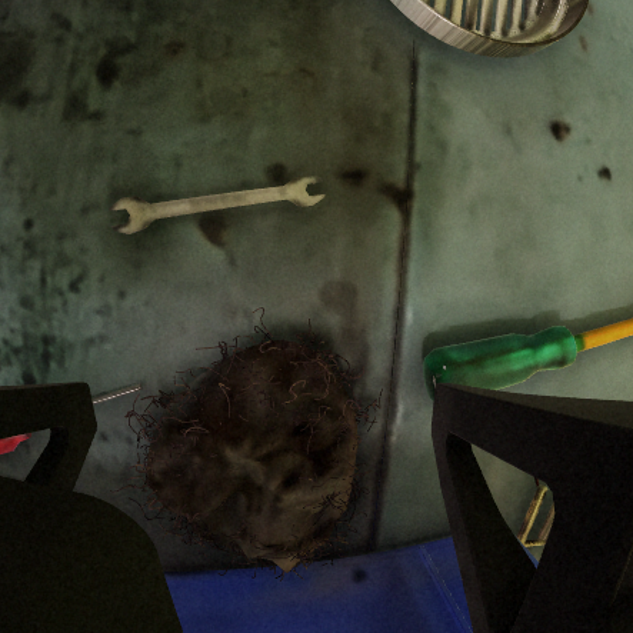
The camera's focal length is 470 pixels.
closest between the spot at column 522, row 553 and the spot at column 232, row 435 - the spot at column 522, row 553
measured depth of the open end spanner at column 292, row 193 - 18.7 centimetres
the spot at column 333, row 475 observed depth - 19.3 centimetres
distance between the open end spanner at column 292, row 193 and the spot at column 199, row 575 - 19.4 centimetres
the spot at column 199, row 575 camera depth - 21.5 centimetres
